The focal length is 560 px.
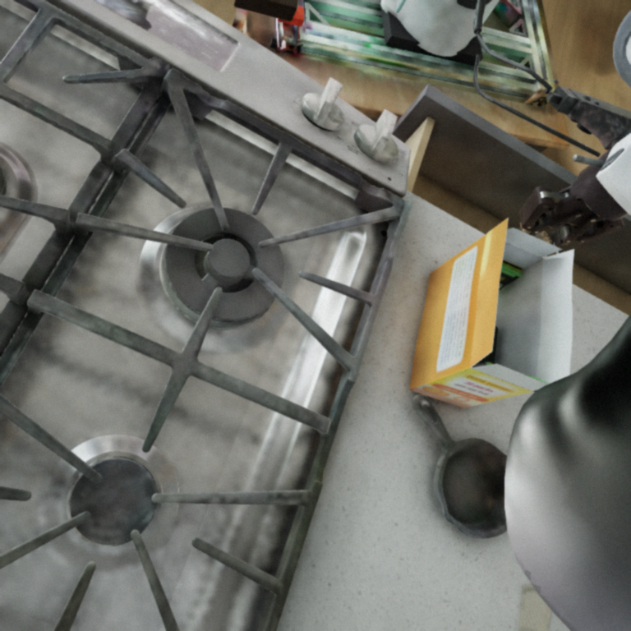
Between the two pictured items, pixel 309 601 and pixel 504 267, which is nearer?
pixel 309 601

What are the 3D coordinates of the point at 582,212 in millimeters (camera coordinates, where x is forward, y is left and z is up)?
(700, -332, 128)

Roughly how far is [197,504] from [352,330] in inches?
8.64

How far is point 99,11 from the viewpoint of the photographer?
0.545 metres

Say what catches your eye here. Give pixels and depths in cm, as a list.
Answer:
- cardboard box (464, 341): 50.9 cm
- small black skillet (471, 468): 57.6 cm
- range knob (330, 117): 60.5 cm

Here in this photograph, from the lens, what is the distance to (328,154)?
58.9 cm

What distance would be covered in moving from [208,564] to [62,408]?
0.607 ft

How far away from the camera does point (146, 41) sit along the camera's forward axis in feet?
1.810

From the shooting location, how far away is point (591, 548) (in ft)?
0.639

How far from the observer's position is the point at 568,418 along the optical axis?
7.56 inches

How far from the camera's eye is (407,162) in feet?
2.149

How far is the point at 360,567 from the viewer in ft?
1.673

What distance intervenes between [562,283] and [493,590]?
30.4 cm

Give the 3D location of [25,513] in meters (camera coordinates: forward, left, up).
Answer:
(0.454, 0.234, -0.159)

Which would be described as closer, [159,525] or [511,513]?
[511,513]

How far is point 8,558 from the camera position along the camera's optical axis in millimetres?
381

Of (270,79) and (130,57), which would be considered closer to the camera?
(130,57)

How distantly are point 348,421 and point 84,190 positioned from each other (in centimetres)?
32.3
